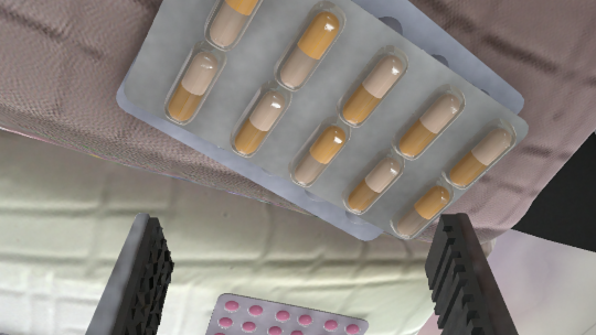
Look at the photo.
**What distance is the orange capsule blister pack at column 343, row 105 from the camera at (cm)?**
12 centimetres

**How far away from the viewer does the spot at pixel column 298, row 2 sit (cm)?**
11 centimetres

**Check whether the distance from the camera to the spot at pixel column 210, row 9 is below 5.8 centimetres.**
no

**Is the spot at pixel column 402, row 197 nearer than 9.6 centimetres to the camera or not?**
no

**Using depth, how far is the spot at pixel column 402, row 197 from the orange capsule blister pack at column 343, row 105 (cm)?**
4 centimetres

